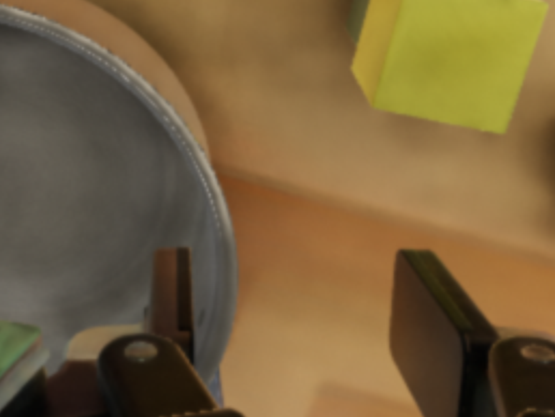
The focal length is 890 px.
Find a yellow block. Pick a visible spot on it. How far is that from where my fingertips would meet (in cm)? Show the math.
Where the fingertips would meet: pixel (288, 285), depth ≈ 16.8 cm
Yellow block: pixel (454, 67), depth ≈ 18.3 cm
Ahead = object depth - fingertip depth = 18.3 - 16.8 = 1.5 cm
Right of the fingertips ≈ 3.6 cm
Down from the fingertips ≈ -4.2 cm
Total distance = sqrt(ahead^2 + right^2 + down^2) = sqrt(1.5^2 + 3.6^2 + (-4.2)^2) = 5.7 cm
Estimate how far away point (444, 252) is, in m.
0.26
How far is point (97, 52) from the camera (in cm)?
18.3
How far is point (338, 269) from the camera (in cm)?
26.5
